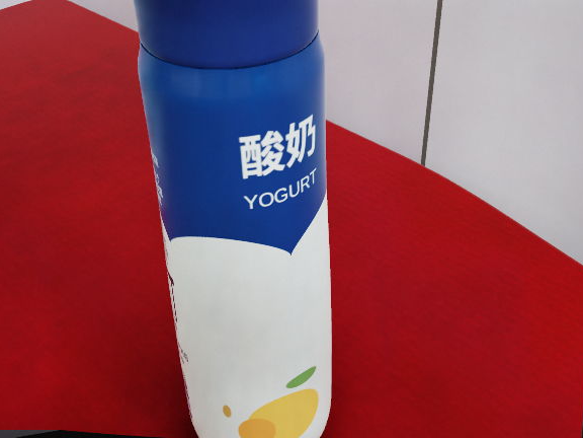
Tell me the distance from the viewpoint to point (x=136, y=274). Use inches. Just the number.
13.1
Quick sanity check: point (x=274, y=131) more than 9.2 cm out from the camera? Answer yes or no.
yes
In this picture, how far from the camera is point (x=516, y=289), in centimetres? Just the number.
31.8
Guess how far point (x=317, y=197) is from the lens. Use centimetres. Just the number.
19.2
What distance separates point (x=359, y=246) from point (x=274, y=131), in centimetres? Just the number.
18.2
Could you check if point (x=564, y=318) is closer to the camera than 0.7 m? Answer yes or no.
yes
